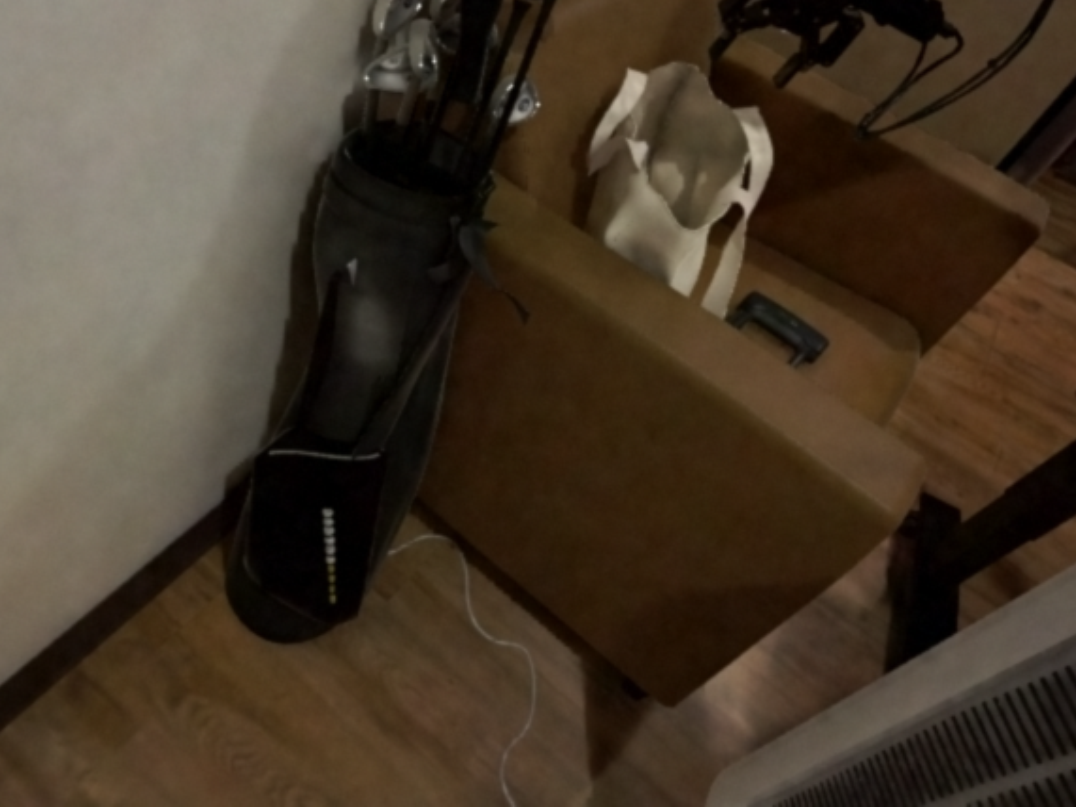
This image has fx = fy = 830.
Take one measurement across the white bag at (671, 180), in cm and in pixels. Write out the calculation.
Physical size ≈ 21.2 cm
Opposite edges: (590, 155), (753, 206)
Size in the image = √((753 - 590)² + (206 - 155)²) = 171 px
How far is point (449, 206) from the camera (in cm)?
86.5
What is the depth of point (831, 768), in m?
0.748
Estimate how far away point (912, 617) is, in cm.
145.5
